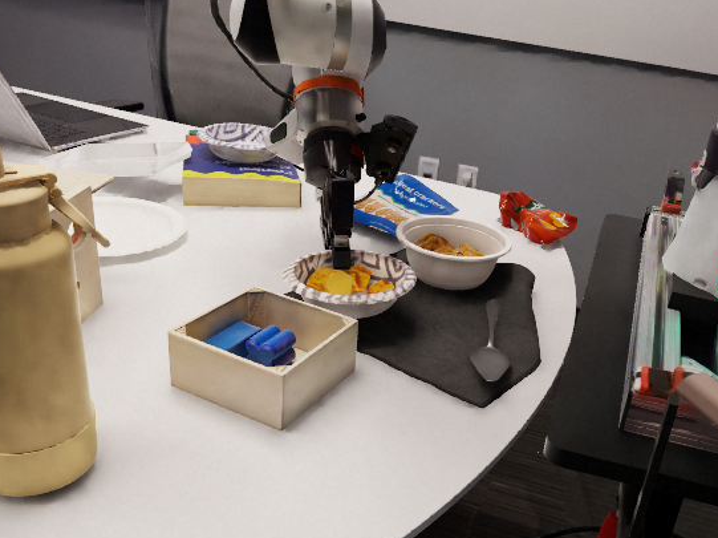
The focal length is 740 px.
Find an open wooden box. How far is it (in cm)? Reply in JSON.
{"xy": [327, 359], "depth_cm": 72.0}
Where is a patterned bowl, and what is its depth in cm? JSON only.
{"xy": [376, 263], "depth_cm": 91.3}
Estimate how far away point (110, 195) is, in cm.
115.1
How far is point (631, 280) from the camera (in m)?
0.84
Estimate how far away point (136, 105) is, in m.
2.16
